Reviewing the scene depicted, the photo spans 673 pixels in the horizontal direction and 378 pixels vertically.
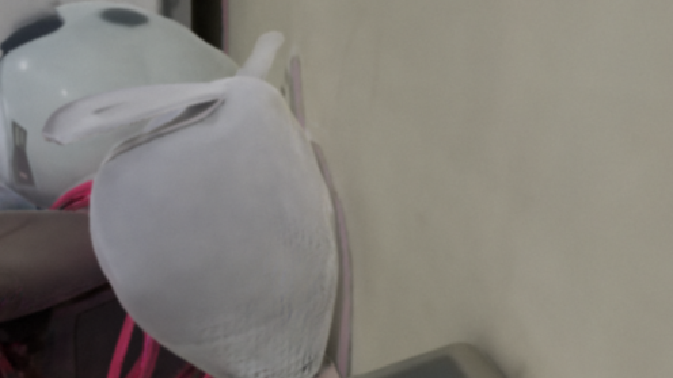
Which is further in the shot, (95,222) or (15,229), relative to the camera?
(15,229)

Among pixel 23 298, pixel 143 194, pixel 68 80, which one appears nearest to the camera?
pixel 143 194

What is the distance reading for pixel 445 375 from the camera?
0.218 m

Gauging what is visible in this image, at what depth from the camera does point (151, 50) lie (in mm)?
474

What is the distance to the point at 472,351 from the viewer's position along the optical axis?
9.13 inches

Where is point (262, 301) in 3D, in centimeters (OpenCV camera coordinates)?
(-4.1, 6.2, 27.6)

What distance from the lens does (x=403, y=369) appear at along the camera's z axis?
219 millimetres

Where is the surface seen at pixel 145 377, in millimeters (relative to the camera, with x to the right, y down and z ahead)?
(-110, 108, 289)

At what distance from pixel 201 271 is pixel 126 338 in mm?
100

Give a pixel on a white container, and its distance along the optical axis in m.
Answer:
(227, 161), 0.264 m

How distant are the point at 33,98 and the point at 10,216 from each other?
4.42 inches

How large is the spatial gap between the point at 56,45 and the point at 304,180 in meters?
0.292

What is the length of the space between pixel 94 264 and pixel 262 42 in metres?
0.224

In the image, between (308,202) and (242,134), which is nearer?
(242,134)

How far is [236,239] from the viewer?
256 millimetres

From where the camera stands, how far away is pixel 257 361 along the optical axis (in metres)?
0.292

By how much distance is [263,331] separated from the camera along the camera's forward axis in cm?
28.4

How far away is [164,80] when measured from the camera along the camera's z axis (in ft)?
1.553
